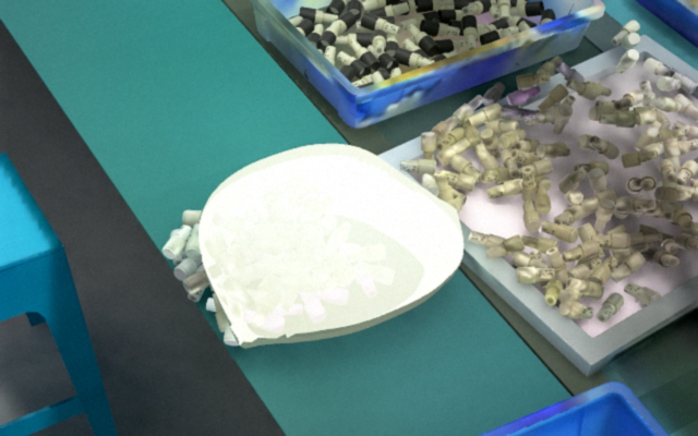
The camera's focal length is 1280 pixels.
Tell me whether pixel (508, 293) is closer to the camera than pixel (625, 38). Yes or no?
Yes.
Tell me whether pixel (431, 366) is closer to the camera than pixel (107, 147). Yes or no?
Yes.
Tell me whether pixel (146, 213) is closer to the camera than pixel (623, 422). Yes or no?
No.
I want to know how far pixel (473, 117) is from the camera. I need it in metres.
1.68 metres.
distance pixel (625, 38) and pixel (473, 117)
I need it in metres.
0.29 metres.
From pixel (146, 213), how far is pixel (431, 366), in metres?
0.41 metres.
